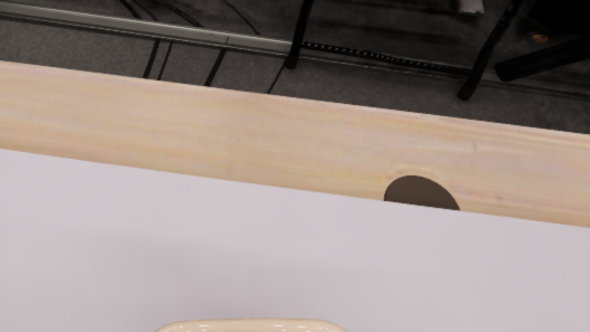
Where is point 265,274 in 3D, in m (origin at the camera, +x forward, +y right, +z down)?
(0.341, -0.026, 0.069)

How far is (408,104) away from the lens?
1.263 meters

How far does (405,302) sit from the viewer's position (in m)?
0.358

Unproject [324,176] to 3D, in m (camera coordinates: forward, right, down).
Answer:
(0.411, 0.016, 0.004)

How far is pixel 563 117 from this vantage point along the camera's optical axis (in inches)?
52.97

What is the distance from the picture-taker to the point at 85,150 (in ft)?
1.201

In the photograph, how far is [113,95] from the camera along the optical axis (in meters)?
0.394

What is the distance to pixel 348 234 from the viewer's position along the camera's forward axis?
1.211 feet

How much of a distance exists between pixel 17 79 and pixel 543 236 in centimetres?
42.7

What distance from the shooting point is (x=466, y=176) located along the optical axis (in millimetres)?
443

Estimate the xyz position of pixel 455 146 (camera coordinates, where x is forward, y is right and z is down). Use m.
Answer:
(0.454, 0.123, -0.023)

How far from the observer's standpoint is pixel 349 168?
42.0cm

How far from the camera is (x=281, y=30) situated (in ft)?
4.228
